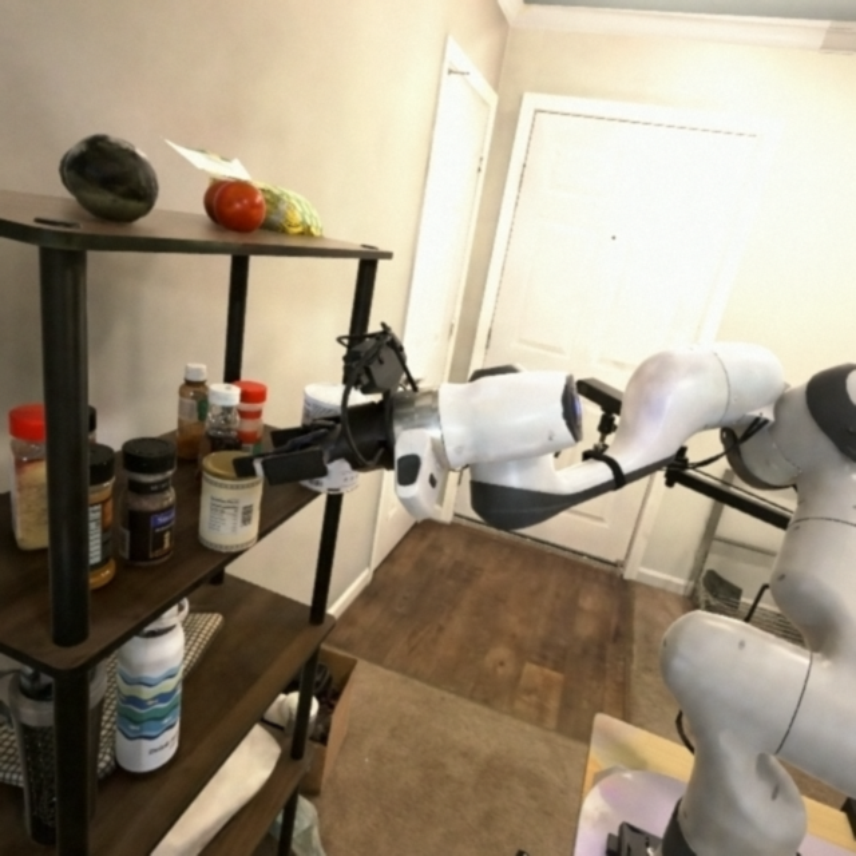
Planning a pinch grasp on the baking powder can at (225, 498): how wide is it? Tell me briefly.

Close to 6.6 cm.

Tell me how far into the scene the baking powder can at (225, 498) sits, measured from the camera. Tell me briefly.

About 65.0 cm.

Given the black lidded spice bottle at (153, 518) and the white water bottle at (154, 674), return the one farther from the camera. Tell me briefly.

That's the white water bottle.

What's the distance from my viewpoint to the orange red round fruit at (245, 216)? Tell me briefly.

The camera is 64.0 cm from the orange red round fruit at (245, 216).

